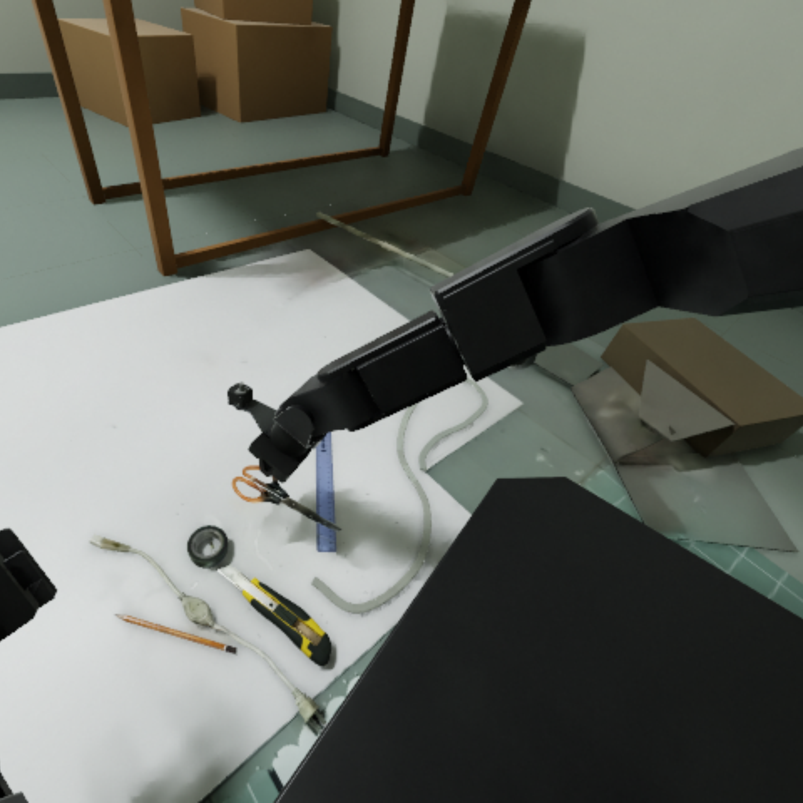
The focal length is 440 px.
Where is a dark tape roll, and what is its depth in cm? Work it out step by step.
Pixel: (201, 534)
Opposite edges: (208, 525), (208, 568)
Size in the image = 568 - 525 = 43 px
True size: about 6.2 cm
Depth = focal length * true size / size in the image = 440 * 6.2 / 43 = 63.4 cm
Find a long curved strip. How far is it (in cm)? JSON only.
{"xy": [393, 593], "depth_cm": 63.7}
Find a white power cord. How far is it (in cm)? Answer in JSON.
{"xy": [201, 613], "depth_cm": 57.9}
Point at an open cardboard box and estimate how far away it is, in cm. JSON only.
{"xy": [656, 383], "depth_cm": 91.4}
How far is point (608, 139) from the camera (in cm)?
163.7
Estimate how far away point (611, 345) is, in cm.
108.6
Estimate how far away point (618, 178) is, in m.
1.662
